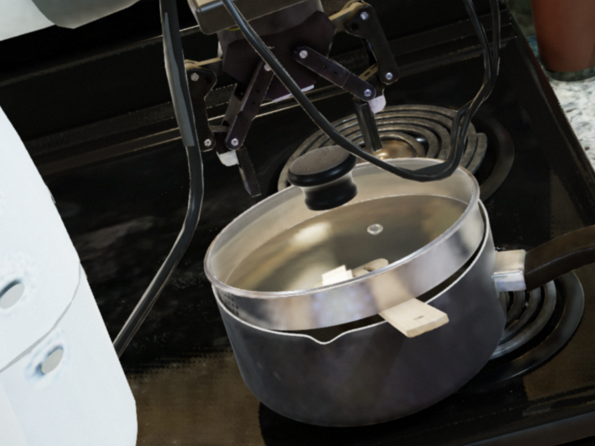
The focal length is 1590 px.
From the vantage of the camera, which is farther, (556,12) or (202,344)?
(556,12)

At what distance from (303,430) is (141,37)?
55.9cm

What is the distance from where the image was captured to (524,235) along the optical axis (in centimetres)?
129.4

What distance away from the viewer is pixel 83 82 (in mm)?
1584

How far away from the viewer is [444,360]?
1.096 meters

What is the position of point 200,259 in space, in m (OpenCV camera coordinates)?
(-0.085, 0.032, 1.385)

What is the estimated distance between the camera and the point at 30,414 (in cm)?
54.7

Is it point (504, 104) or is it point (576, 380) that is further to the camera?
point (504, 104)

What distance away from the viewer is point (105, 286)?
1387 mm

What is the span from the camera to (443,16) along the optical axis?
1.586m

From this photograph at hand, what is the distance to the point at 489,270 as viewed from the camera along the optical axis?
111.7 cm

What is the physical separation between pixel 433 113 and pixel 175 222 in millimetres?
257

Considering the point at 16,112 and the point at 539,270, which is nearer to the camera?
the point at 539,270

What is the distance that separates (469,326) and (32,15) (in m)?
0.607

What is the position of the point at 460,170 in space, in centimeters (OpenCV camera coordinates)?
(11.9, -3.8, 116.0)

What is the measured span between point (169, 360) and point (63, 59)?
17.02 inches

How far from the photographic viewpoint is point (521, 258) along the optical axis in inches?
44.44
